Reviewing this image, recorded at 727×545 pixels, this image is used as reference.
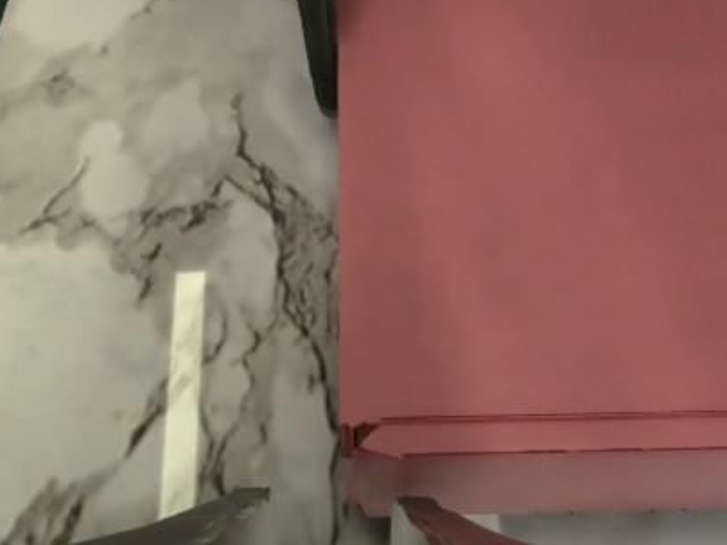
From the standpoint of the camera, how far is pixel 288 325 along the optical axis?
131 millimetres

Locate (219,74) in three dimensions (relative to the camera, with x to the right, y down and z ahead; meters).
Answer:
(-0.033, -0.046, 0.169)

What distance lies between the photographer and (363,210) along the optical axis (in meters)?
0.114

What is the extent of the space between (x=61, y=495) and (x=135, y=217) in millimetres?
57

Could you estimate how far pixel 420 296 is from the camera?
4.12 inches

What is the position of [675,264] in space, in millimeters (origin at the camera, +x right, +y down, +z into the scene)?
(46, -1, 107)

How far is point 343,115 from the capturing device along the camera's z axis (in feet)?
0.411

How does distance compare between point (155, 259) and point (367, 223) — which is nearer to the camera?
point (367, 223)

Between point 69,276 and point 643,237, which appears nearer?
point 643,237

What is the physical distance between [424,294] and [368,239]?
0.013 m

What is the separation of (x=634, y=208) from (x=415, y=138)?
1.46 inches

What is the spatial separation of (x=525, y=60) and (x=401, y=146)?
0.031 metres

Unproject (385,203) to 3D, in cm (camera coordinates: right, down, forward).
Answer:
(0.3, -1.1, 11.4)

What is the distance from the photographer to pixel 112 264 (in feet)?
0.457

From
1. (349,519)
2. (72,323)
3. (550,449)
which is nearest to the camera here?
(550,449)

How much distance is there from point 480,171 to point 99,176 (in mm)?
82

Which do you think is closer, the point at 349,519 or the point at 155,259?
the point at 349,519

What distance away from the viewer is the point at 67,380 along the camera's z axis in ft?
0.412

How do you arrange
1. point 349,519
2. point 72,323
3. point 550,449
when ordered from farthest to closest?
point 72,323 > point 349,519 > point 550,449

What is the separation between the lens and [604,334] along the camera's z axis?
0.101m

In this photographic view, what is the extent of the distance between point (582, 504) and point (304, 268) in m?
0.065

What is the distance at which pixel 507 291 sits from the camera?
10.5cm

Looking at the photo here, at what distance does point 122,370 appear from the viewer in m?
0.126
